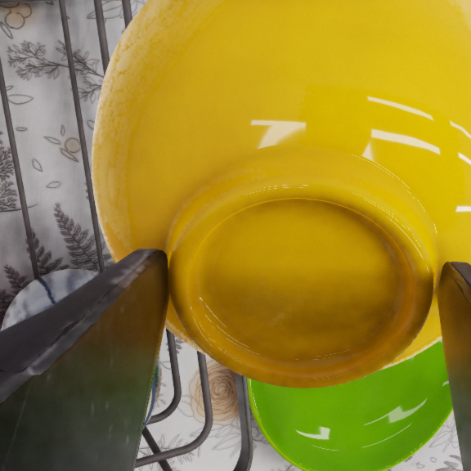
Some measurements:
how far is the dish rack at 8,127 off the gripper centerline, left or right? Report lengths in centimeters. 13.3 centimetres to the left
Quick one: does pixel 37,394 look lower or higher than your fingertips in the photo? lower
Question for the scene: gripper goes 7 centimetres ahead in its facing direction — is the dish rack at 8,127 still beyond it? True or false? true
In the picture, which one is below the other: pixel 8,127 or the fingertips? the fingertips
